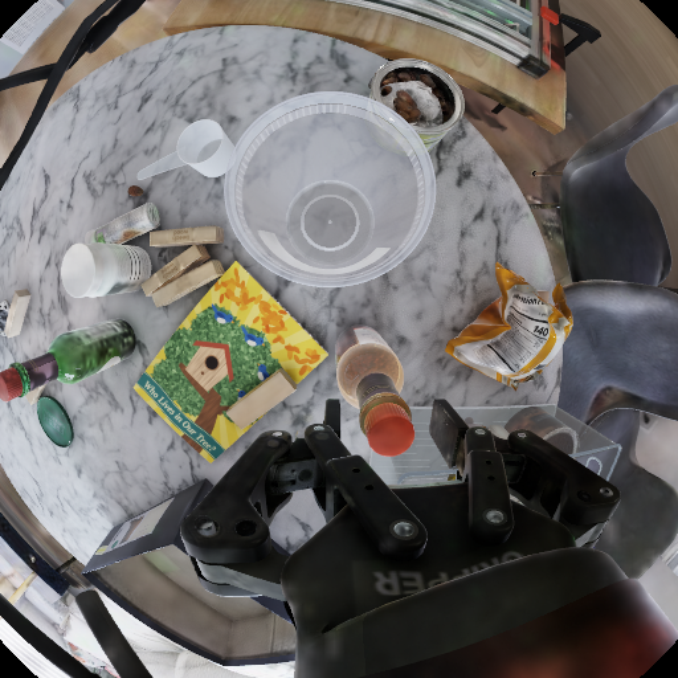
Going 100 mm along the direction the fingers point: short of the measuring cup at (197, 143) still? Reply YES or NO.
=> YES
Gripper needs to face the measuring cup at (197, 143). What's the shift across and up/down?
=> left by 164 mm and up by 214 mm
How deep is the brown bottle at (356, 374) relative to the fingertips, in the gripper's pointing direction?
=> approximately 39 mm
How far must you still advance to be level with the translucent large tub at (363, 179)?
=> approximately 120 mm
What's the straight-line gap from fingertip to the yellow picture book at (223, 354)?
=> approximately 198 mm
Along the line the hand is pointing, how far ahead of the fingertips does the surface at (237, 391) lie?
=> approximately 140 mm
Measure the sideways offset of the orange snack bag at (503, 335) from the jaws.
=> right by 136 mm
